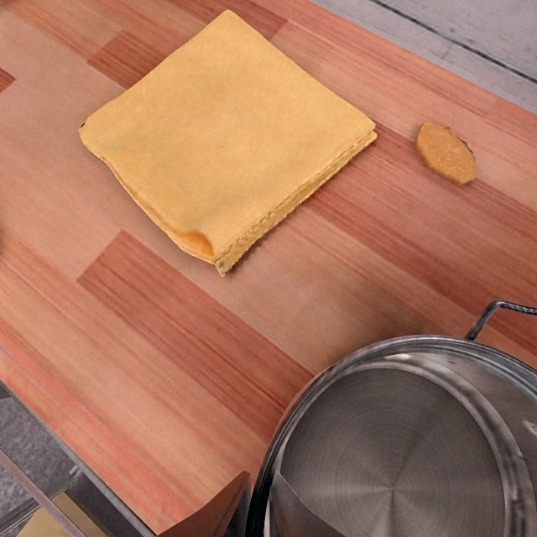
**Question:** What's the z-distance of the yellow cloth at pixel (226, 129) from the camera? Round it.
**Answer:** About 0.13 metres from the camera.

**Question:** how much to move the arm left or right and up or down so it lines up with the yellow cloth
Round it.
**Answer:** Slide 0.02 metres to the left and 0.12 metres up.

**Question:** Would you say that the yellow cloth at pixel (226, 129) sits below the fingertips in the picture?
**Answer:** No.

